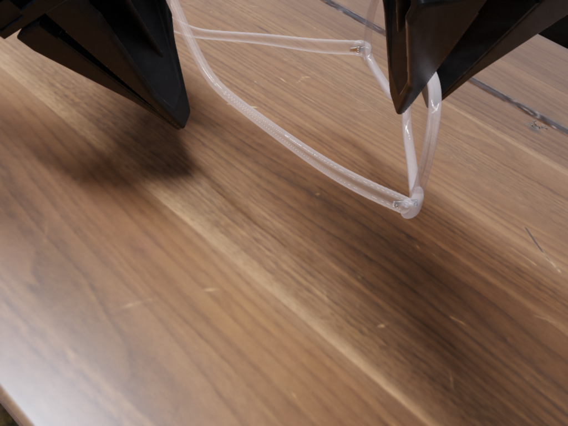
The clear glasses at (421, 143) are how far from the camera? Use a full sentence. Answer: The distance from the camera to the clear glasses at (421, 143) comes out to 0.194 meters.
Which object, pixel (173, 397) or pixel (473, 136), has more distance to the camera? Use a full sentence. Answer: Comparing pixel (473, 136) and pixel (173, 397), the more distant object is pixel (473, 136).
nearer the camera? pixel (333, 152) or pixel (268, 424)
Use a full sentence. Answer: In this photo, of pixel (333, 152) and pixel (268, 424), the one closer to the camera is pixel (268, 424).
I wonder if pixel (113, 202) is further away from the camera than pixel (74, 268). Answer: yes
Report the depth value at pixel (508, 409). Use a full sentence. Answer: The camera depth at pixel (508, 409) is 0.205 meters.
Tell me how far it is between pixel (473, 136) and the clear glasses at (421, 143). Use a full sentence. Answer: From pixel (473, 136) to the clear glasses at (421, 143) it is 0.211 meters.
